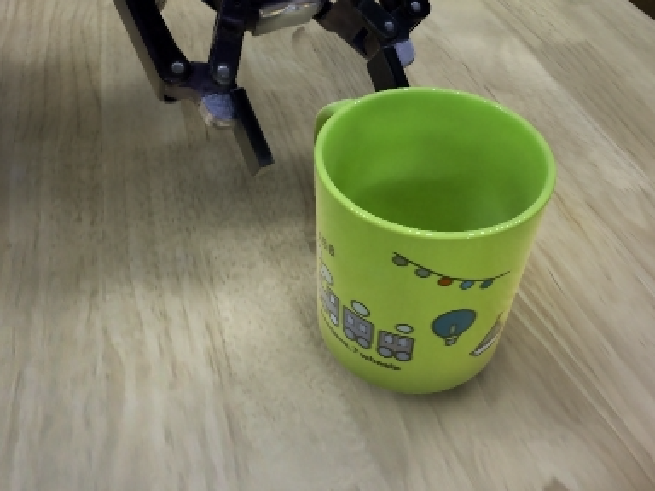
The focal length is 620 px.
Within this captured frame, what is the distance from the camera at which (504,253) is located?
0.666 ft

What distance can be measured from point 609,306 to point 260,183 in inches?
7.62

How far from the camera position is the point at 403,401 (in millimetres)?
258

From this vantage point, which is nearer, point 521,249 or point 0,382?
point 521,249

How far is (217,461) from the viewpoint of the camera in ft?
0.790

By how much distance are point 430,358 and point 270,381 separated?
7.0cm

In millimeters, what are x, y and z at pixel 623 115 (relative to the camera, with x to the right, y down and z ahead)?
(192, -85, 400)

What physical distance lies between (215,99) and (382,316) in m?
0.121

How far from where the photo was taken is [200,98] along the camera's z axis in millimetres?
269

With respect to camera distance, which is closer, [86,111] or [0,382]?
[0,382]

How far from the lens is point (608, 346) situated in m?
0.277

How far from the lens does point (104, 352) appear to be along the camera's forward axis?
0.275m

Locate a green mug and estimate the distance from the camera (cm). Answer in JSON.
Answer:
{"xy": [386, 207], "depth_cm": 29.0}

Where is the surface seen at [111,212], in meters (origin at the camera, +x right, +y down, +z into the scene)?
(-0.116, -0.018, 0.337)

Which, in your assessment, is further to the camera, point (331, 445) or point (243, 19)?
point (243, 19)

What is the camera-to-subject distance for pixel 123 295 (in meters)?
0.297

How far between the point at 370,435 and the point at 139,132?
0.242 m

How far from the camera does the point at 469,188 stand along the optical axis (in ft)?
0.889
